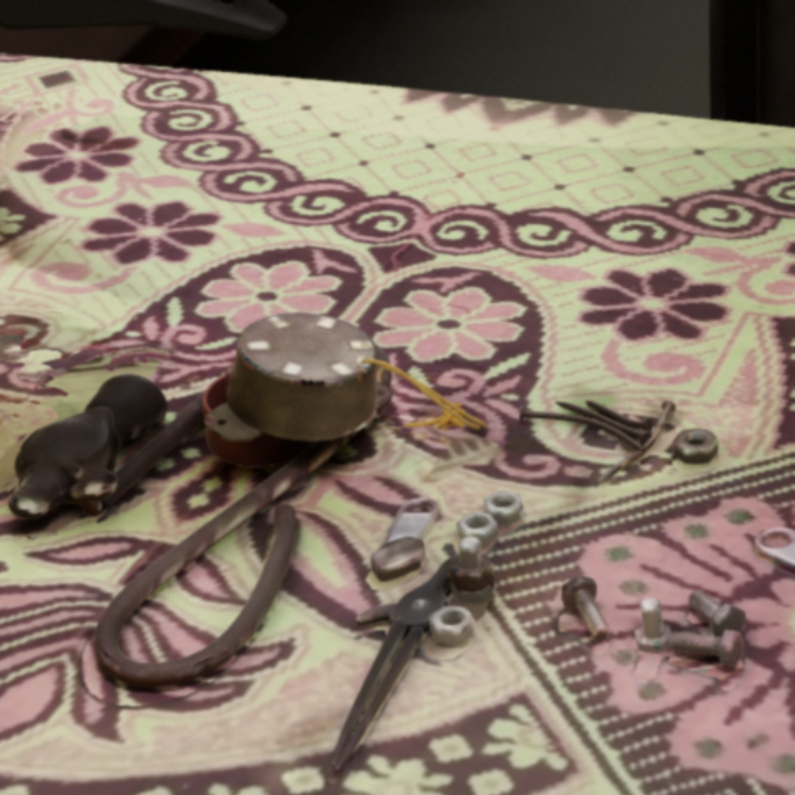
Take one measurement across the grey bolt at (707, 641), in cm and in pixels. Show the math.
True span ≈ 2.2 cm
Endpoints: (672, 633), (741, 650)
Apparent span = sqrt((741 - 672)^2 + (650 - 633)^2) = 71 px
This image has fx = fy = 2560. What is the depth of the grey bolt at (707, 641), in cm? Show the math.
Distance = focal length * true span / apparent span = 2560 * 2.2 / 71 = 79.3 cm
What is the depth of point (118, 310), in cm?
100.3
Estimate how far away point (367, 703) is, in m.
0.782
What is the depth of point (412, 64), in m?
2.252
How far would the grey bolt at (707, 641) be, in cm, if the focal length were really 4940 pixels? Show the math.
Distance = focal length * true span / apparent span = 4940 * 2.2 / 71 = 153.1 cm
